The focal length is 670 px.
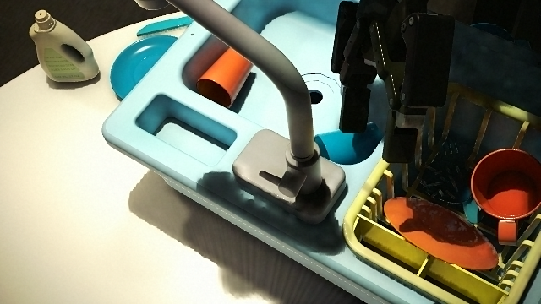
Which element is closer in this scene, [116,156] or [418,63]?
[418,63]

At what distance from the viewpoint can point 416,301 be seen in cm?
48.8

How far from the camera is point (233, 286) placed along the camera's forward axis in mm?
611

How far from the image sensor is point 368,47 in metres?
0.495

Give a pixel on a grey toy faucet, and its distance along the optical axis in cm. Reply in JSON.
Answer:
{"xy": [314, 196], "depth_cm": 52.4}

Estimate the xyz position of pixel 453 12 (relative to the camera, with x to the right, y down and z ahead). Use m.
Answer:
(0.583, -0.446, 2.140)

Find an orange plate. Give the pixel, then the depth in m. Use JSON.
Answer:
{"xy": [423, 219], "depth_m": 0.525}

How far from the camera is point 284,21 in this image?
0.719m

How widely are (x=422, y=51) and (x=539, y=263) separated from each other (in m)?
0.192

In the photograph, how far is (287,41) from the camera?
27.74 inches

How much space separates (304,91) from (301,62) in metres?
0.266

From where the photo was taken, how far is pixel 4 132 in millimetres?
731

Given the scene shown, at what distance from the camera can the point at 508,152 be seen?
1.790 feet

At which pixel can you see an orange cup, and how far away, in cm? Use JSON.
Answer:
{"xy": [508, 183], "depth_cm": 57.3}

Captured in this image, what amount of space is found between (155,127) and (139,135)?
0.044 metres

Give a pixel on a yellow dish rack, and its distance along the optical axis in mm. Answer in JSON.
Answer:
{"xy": [376, 247], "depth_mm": 554}

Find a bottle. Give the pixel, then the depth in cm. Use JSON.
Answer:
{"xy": [62, 40], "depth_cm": 70.5}

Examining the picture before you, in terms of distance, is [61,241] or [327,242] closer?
[327,242]

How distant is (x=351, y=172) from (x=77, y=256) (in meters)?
0.281

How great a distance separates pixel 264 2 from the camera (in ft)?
2.309

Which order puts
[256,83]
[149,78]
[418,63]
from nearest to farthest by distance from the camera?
1. [418,63]
2. [149,78]
3. [256,83]

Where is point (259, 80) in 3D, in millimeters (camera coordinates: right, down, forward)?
(-11, -73, 682)

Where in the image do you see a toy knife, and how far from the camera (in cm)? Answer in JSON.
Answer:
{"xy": [171, 25], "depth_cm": 78.5}
